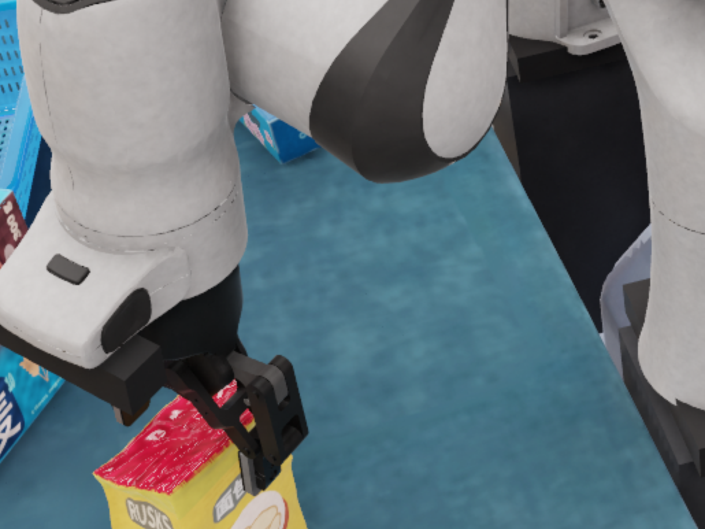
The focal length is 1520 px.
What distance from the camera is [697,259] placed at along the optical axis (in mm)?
913

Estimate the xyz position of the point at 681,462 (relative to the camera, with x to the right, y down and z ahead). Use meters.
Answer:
(0.212, 0.128, 0.975)

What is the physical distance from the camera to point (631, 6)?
846 mm

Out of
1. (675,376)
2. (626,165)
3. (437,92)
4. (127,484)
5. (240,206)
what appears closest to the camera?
(437,92)

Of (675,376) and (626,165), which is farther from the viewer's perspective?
(626,165)

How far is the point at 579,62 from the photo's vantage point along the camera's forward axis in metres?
1.35

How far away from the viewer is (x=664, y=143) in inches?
34.56

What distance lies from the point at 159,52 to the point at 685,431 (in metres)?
0.49

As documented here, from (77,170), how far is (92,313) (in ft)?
0.21

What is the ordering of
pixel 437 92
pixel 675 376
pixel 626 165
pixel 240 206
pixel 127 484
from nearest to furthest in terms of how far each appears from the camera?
1. pixel 437 92
2. pixel 240 206
3. pixel 127 484
4. pixel 675 376
5. pixel 626 165

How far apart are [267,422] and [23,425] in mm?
385

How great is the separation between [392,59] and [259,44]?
0.234 feet

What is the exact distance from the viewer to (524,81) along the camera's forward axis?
1356 mm

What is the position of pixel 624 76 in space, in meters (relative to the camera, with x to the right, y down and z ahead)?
(0.250, -0.173, 1.386)

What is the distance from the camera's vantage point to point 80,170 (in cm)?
68.0

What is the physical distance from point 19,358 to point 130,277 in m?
0.43

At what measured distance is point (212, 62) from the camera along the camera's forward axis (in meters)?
0.66

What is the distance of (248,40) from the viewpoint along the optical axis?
0.69m

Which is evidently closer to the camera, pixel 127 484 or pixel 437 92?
pixel 437 92

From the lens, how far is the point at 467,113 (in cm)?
66.7

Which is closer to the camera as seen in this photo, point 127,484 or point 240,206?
point 240,206

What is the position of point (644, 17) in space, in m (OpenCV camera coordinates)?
(0.164, -0.139, 0.846)

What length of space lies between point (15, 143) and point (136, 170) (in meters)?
0.58
